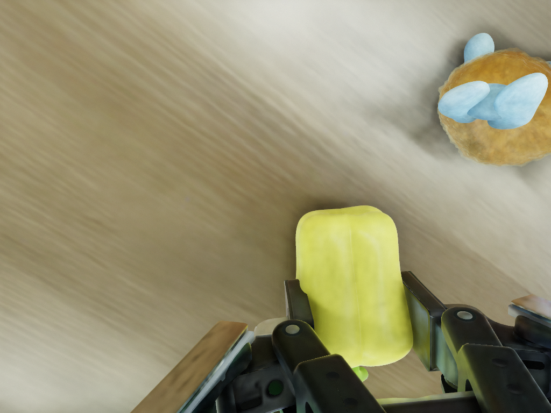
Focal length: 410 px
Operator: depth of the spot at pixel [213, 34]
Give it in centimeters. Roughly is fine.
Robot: 16
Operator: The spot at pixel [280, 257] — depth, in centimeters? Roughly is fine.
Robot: 19
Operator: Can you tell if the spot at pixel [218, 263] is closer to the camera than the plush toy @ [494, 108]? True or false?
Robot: false
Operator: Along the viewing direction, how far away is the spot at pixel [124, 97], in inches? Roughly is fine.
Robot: 7
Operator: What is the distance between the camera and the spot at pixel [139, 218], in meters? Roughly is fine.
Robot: 0.18
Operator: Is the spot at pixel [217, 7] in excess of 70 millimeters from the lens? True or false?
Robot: true
